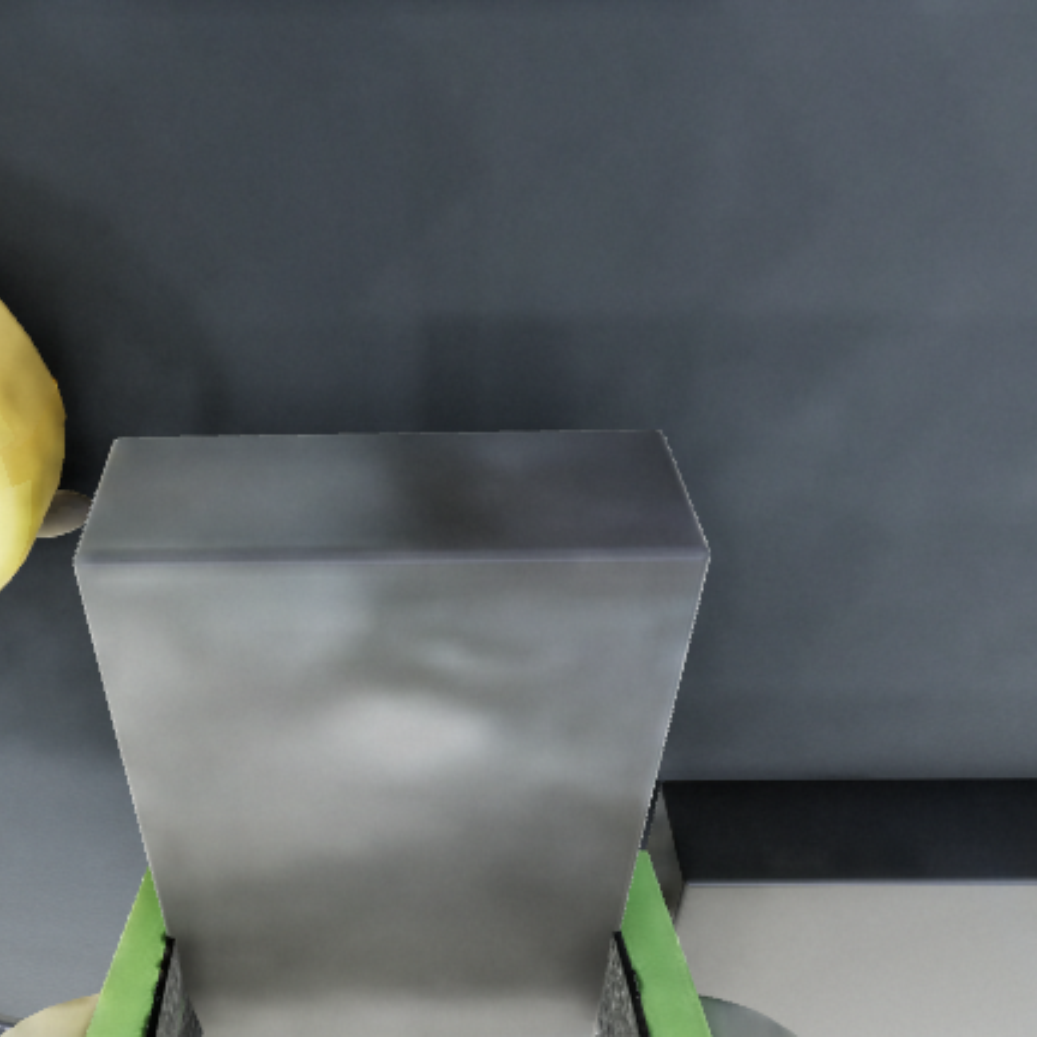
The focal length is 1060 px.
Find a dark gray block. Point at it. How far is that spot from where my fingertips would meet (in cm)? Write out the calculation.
Where the fingertips would meet: pixel (397, 896), depth ≈ 15.8 cm
Dark gray block: pixel (450, 850), depth ≈ 12.1 cm
Ahead = object depth - fingertip depth = 12.1 - 15.8 = -3.7 cm
Right of the fingertips ≈ 0.6 cm
Down from the fingertips ≈ -1.8 cm
Total distance = √(ahead² + right² + down²) = √((-3.7)² + 0.6² + (-1.8)²) = 4.2 cm
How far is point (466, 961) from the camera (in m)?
0.136
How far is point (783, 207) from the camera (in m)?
0.120
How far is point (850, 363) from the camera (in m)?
0.132
